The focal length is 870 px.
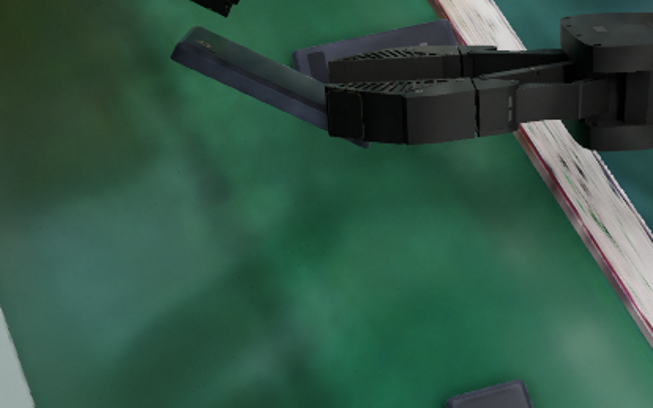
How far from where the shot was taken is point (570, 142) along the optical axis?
573 millimetres

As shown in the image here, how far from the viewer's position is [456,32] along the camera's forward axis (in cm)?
61.2

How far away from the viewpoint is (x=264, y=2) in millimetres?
636

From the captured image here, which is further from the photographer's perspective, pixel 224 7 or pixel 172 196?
pixel 172 196

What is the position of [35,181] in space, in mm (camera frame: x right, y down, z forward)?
(-198, -15, 593)

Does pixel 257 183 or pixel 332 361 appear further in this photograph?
pixel 257 183

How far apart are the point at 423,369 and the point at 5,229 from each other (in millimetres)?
291

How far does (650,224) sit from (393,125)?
217mm

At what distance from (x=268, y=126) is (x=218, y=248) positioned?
9.3cm

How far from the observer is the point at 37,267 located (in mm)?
569

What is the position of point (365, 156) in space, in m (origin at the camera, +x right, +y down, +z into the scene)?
(0.026, -0.032, 0.583)

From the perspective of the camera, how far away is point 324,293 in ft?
1.802

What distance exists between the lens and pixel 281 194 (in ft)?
1.893

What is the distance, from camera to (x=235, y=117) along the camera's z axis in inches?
23.68

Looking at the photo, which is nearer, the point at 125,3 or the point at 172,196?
the point at 172,196

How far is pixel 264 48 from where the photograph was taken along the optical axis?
2.038 ft

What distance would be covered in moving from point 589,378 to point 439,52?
8.40 inches

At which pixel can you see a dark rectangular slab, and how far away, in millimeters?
(240, 63), 455 millimeters
